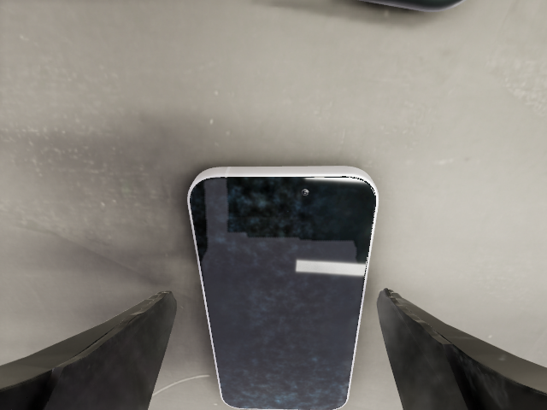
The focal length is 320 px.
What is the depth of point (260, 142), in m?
0.121
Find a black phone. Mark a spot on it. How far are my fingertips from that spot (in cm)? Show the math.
Where the fingertips would meet: pixel (272, 285), depth ≈ 13.6 cm
Black phone: pixel (254, 242), depth ≈ 12.8 cm
Ahead = object depth − fingertip depth = 12.8 − 13.6 = -0.8 cm
Right of the fingertips ≈ -0.7 cm
Down from the fingertips ≈ -1.9 cm
Total distance = √(ahead² + right² + down²) = √((-0.8)² + (-0.7)² + (-1.9)²) = 2.2 cm
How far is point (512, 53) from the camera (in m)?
0.105
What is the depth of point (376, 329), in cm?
16.5
